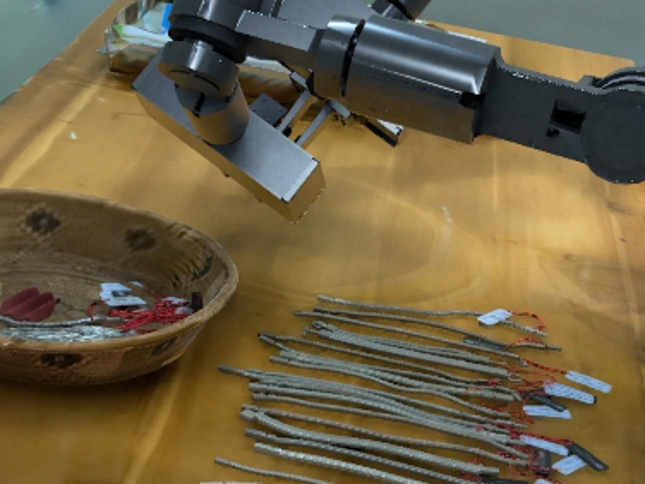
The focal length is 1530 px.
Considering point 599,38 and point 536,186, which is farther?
point 599,38

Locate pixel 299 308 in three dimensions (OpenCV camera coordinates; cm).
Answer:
(-2.0, 5.7, 131.3)

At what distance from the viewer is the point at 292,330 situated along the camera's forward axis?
4.169 feet

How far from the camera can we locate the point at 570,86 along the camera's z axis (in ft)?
3.406

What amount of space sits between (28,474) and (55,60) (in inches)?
36.63

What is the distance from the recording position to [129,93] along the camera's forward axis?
1.781 metres

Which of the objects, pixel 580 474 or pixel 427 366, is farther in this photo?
pixel 427 366

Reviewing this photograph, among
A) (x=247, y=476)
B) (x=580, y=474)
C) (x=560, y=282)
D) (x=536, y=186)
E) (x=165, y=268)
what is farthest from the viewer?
(x=536, y=186)

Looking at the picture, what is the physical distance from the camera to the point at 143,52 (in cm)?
179.9

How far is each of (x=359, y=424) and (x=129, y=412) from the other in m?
0.171

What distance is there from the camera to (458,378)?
1228mm

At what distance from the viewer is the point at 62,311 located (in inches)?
48.11

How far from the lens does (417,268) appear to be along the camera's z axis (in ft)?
4.711

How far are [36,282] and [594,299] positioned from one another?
52.2 cm

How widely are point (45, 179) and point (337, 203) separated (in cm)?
29.3

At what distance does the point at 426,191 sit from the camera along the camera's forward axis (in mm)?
1636

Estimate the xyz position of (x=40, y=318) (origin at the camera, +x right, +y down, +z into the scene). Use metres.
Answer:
(-0.221, 0.060, 1.200)
